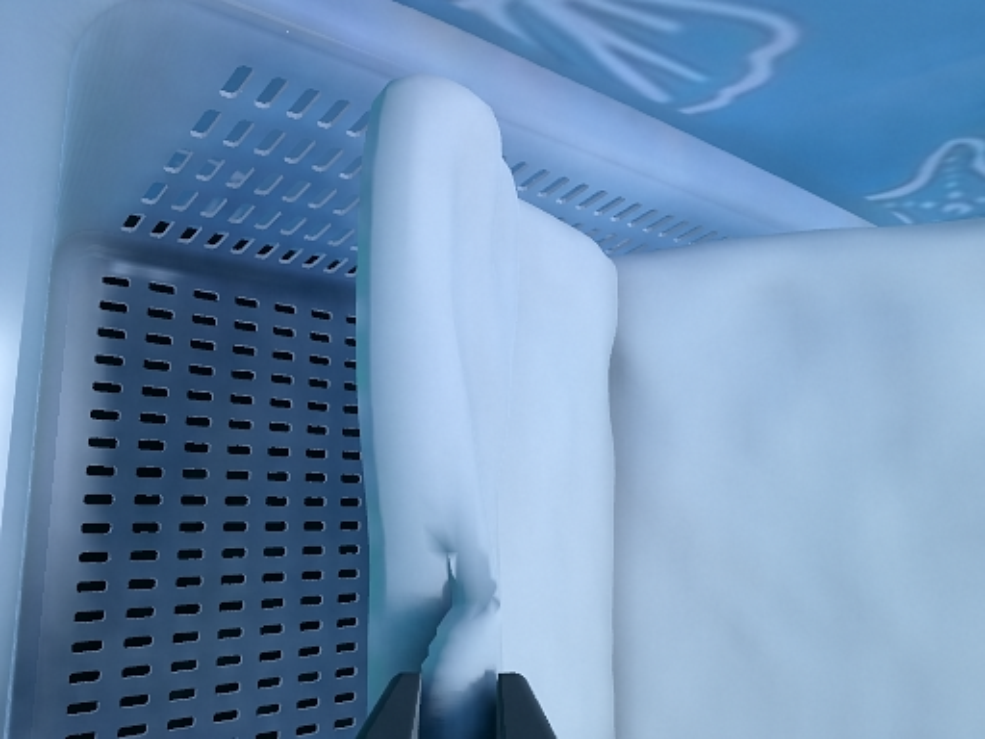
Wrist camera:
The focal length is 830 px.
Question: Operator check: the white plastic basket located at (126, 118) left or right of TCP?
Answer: Left

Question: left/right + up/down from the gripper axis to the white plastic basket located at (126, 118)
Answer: 0.073 m to the left, 0.055 m up

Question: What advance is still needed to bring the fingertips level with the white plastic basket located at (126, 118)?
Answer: 0.109 m

